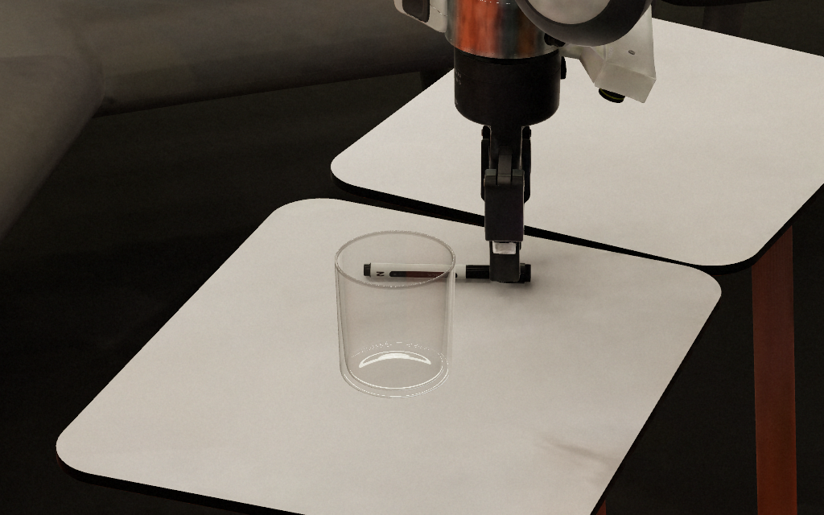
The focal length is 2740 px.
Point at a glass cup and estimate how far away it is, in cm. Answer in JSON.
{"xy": [409, 360], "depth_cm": 183.2}
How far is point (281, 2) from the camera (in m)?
2.92
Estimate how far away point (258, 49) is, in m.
2.91
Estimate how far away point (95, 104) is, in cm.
284.4
